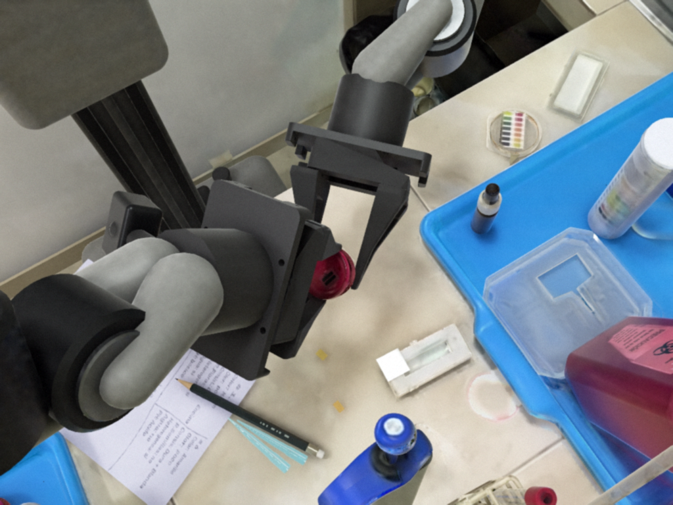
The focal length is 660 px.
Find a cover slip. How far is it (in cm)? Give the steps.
Location: (390, 368)
Edge pixels: (381, 370), (404, 358)
Span in the image = √((404 - 381)² + (370 - 358)²) = 26 px
Real span ≈ 2.2 cm
Distance from the camera = focal length × real span / span in the image = 660 × 2.2 / 26 = 55.8 cm
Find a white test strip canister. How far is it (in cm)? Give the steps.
Location: (641, 179)
Edge pixels: (615, 175), (653, 202)
Span in the image = √((653 - 615)² + (202 - 175)²) = 47 px
Real span ≈ 3.8 cm
Distance from the camera = focal length × real span / span in the image = 660 × 3.8 / 47 = 53.4 cm
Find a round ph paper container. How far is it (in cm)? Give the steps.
Location: (511, 129)
Edge pixels: (488, 117), (535, 147)
Span in the image = √((535 - 488)² + (147 - 117)²) = 56 px
Real span ≈ 5.7 cm
Distance from the camera = focal length × real span / span in the image = 660 × 5.7 / 56 = 67.2 cm
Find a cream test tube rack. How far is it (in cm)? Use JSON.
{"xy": [481, 490], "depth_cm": 50.7}
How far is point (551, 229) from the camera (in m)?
0.632
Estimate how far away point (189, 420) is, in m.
0.580
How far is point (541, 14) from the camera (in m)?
1.775
